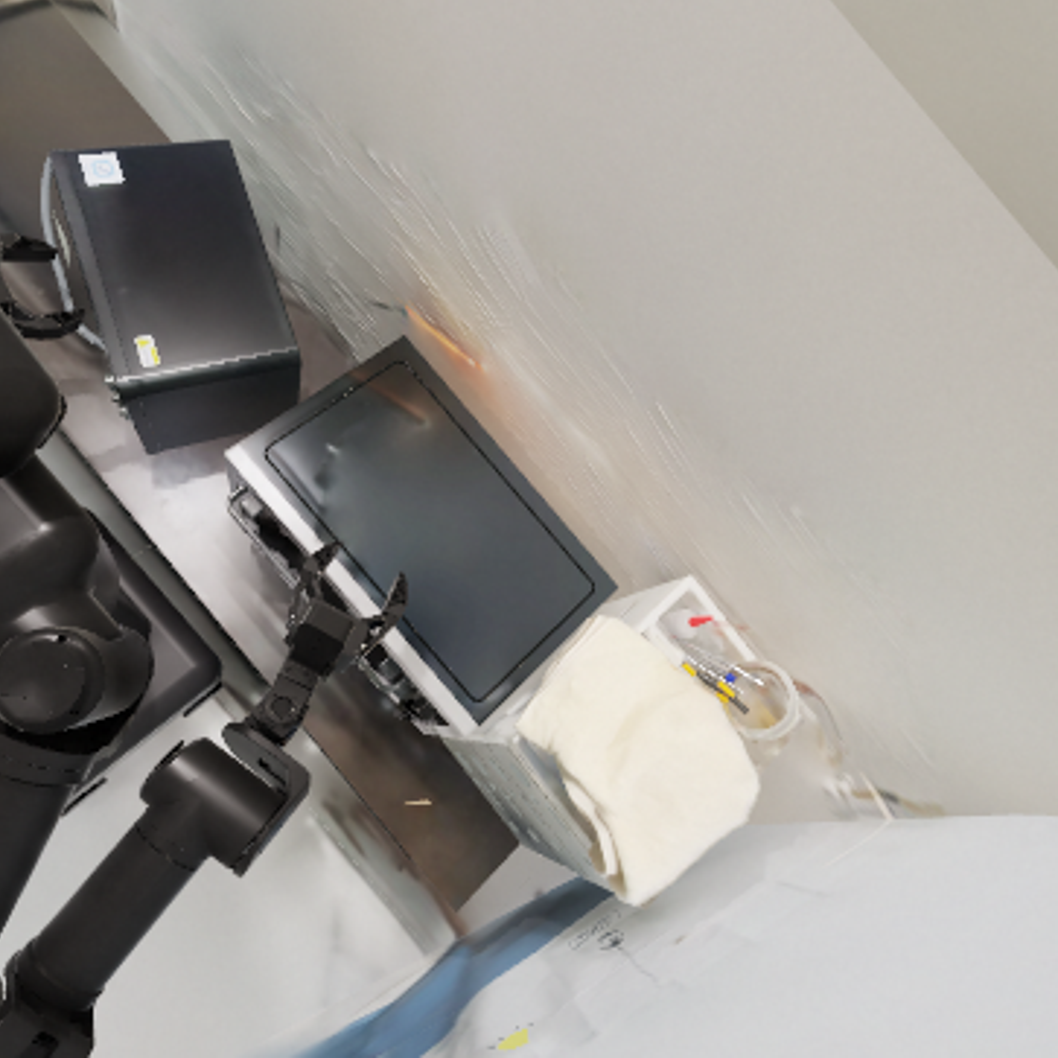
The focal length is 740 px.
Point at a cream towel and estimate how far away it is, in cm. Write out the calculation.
Position in the image: (648, 744)
Endpoints: (556, 658), (708, 848)
Size in pixels = sqrt((708 - 556)^2 + (848 - 658)^2) = 243 px
True size ≈ 29.2 cm
Depth = focal length * true size / size in pixels = 740 * 29.2 / 243 = 88.9 cm
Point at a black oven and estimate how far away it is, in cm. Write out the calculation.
Position in the image: (190, 199)
Endpoints: (93, 310), (267, 252)
Size in pixels = sqrt((267 - 93)^2 + (310 - 252)^2) = 183 px
True size ≈ 26.9 cm
Depth = focal length * true size / size in pixels = 740 * 26.9 / 183 = 108.8 cm
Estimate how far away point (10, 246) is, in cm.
97.9
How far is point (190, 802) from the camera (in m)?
0.681
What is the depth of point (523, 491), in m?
1.155
